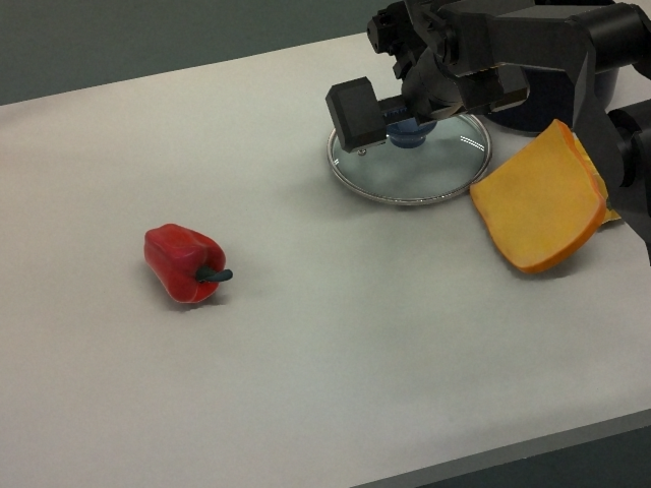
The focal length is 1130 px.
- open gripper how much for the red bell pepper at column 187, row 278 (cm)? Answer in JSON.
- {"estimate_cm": 6.0}
